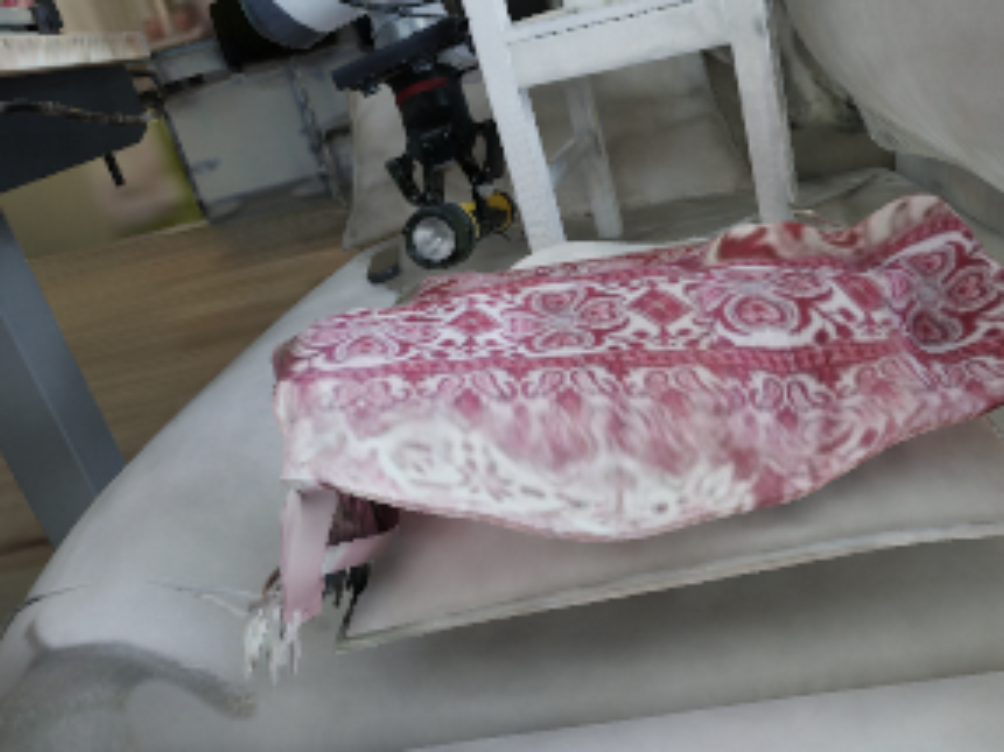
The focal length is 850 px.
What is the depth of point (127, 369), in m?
2.450
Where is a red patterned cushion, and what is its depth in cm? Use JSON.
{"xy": [897, 323], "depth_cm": 38.8}
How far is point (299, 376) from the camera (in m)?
0.350
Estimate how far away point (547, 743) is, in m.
0.401
